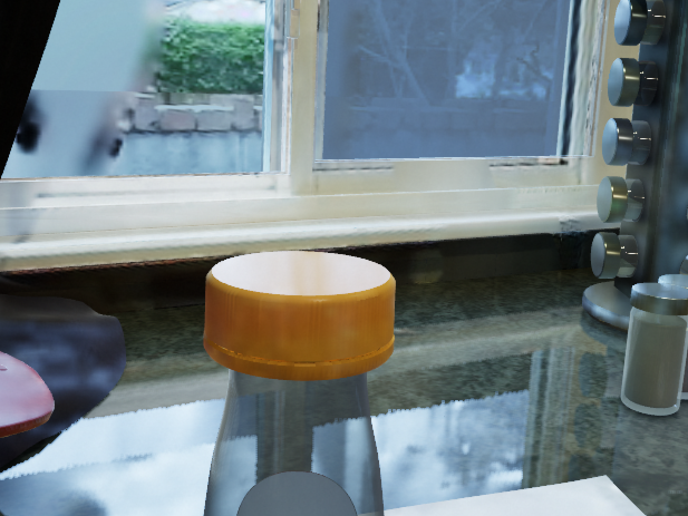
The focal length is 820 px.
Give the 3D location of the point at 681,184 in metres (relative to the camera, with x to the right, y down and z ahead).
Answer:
(0.315, -0.069, 0.763)

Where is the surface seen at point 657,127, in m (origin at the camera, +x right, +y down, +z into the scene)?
(0.295, -0.123, 0.768)

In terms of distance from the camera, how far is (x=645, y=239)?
79.2cm

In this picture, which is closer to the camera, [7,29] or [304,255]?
[304,255]

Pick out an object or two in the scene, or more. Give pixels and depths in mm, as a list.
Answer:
- spice jar (636, 19): 755 mm

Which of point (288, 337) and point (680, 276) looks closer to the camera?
point (288, 337)

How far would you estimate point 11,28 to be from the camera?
628 millimetres

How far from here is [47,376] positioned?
0.59m

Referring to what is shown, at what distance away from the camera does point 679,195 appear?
2.510 ft

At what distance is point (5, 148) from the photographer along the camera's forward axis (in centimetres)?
62.9

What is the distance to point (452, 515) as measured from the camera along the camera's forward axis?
0.46 metres

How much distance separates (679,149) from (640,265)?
0.390ft

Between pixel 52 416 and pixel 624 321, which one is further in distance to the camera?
pixel 624 321

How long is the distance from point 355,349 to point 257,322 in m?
0.03

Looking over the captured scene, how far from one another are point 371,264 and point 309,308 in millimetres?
40

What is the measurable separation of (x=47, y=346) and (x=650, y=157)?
1.867 feet

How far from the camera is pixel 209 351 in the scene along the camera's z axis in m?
0.22

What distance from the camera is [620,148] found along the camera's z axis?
2.567 feet
